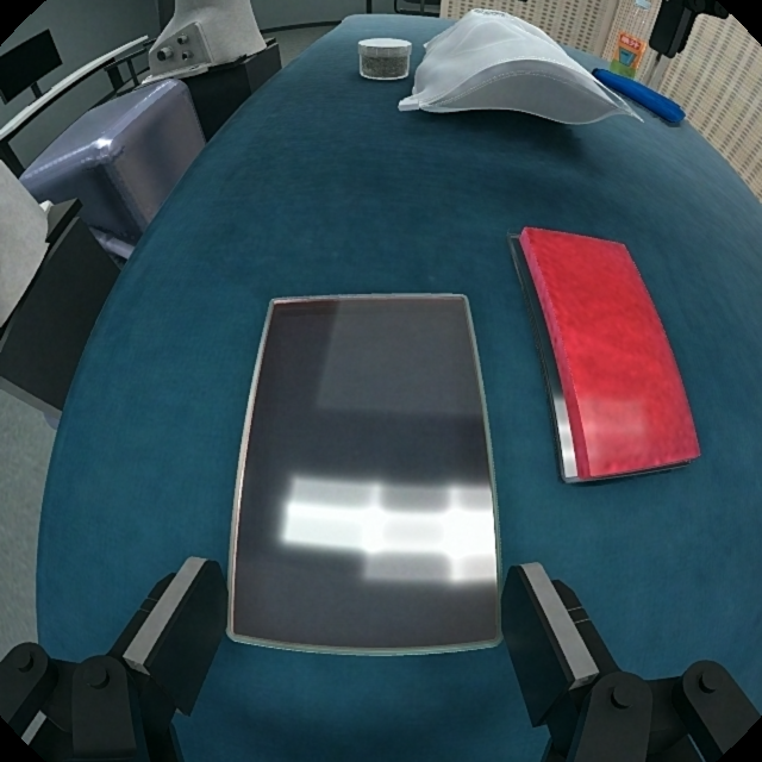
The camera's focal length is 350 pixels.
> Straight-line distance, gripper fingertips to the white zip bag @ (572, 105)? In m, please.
0.319
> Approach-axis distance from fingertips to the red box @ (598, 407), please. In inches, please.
1.7
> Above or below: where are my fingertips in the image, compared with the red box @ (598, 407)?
below
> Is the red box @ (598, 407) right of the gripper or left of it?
right
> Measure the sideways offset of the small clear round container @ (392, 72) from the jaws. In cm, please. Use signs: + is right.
+1.6
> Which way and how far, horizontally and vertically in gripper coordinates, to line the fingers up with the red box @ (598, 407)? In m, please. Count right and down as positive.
+0.086, -0.036
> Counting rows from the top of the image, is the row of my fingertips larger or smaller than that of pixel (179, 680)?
smaller
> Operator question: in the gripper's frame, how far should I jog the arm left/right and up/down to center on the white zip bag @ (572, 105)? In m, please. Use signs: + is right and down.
+0.150, -0.237
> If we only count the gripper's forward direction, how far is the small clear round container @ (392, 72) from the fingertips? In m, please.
0.244
